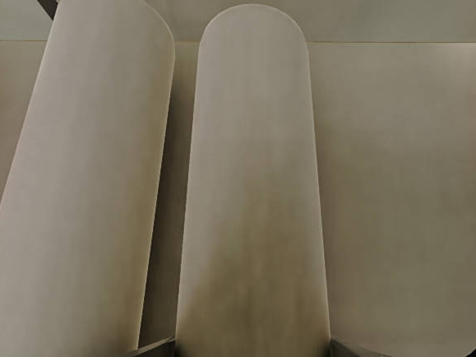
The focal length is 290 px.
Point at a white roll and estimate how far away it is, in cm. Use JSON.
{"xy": [258, 87], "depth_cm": 12.4}
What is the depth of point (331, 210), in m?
0.176
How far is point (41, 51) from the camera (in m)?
0.207
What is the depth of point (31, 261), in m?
0.105
